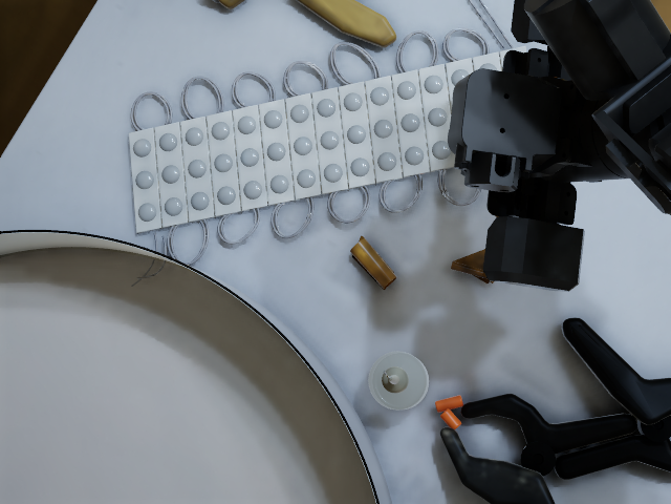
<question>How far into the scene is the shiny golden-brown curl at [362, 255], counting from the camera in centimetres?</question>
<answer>94 centimetres</answer>
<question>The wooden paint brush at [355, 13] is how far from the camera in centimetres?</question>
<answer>96 centimetres</answer>
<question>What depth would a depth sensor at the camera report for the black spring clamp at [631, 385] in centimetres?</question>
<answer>89 centimetres</answer>
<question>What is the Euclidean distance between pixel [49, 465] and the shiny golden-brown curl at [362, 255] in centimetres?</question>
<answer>28 centimetres</answer>
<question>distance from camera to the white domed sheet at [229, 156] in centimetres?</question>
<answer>97 centimetres</answer>
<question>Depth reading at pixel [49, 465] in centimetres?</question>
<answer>96 centimetres</answer>
